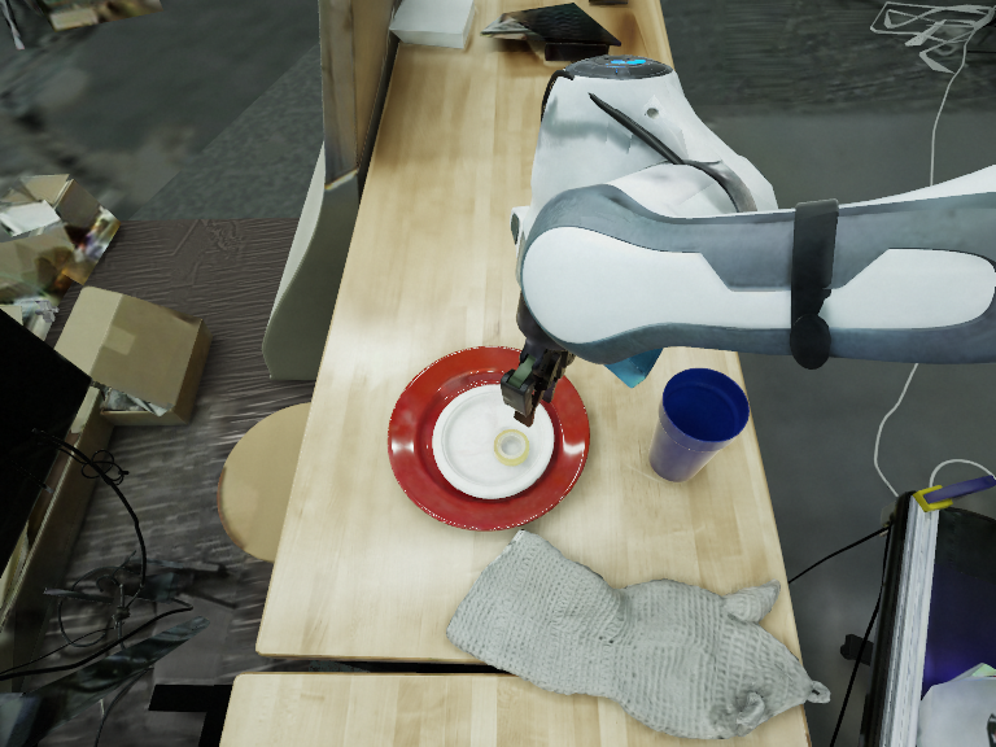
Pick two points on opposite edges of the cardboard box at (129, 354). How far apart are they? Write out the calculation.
Real size ≈ 40.4 cm
Endpoints: (110, 422), (146, 300)
Size in pixels = √((146 − 110)² + (422 − 300)²) = 127 px
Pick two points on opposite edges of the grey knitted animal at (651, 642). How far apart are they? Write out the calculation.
Real size ≈ 36.8 cm
Endpoints: (458, 605), (806, 673)
Size in pixels = √((806 − 458)² + (673 − 605)²) = 355 px
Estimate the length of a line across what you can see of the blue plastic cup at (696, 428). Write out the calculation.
Real size ≈ 8.5 cm
Endpoints: (662, 394), (719, 451)
Size in pixels = √((719 − 662)² + (451 − 394)²) = 81 px
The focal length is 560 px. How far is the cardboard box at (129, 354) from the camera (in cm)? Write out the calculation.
Distance = focal length × real size / size in pixels = 560 × 40.4 / 127 = 178.1 cm
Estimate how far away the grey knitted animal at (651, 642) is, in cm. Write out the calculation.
Distance = focal length × real size / size in pixels = 560 × 36.8 / 355 = 58.1 cm
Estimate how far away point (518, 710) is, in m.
0.579
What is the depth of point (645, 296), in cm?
27.6
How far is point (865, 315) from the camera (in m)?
0.217
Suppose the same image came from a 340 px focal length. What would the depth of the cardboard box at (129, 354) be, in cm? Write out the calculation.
Distance = focal length × real size / size in pixels = 340 × 40.4 / 127 = 108.2 cm
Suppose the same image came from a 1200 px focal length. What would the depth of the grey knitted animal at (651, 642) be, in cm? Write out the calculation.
Distance = focal length × real size / size in pixels = 1200 × 36.8 / 355 = 124.4 cm
